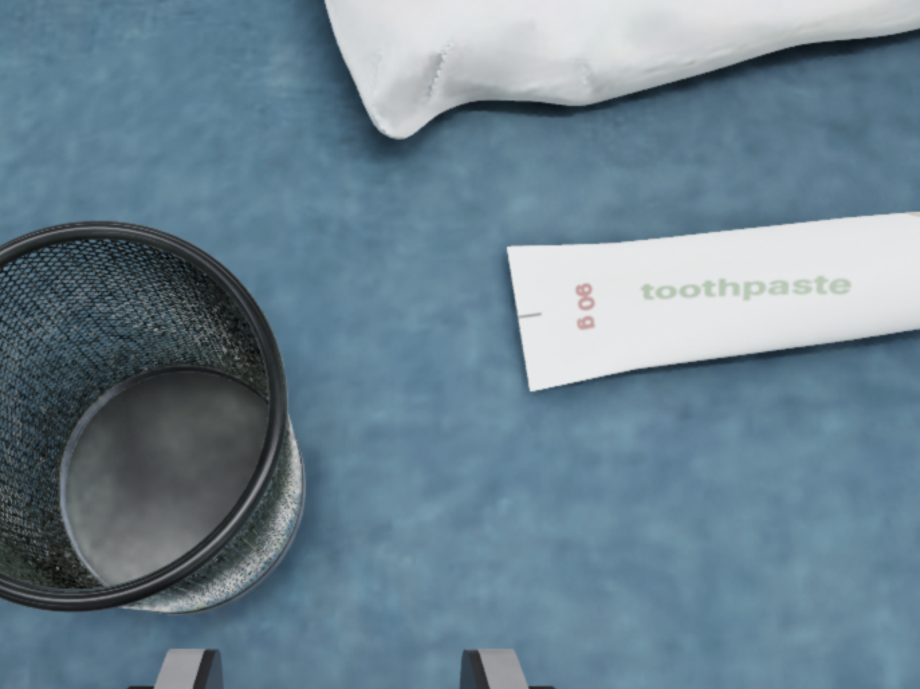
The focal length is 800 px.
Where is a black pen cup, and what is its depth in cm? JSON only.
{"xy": [172, 526], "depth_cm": 26.4}
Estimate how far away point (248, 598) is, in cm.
26.3
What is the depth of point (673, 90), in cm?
30.6
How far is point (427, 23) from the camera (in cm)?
28.1
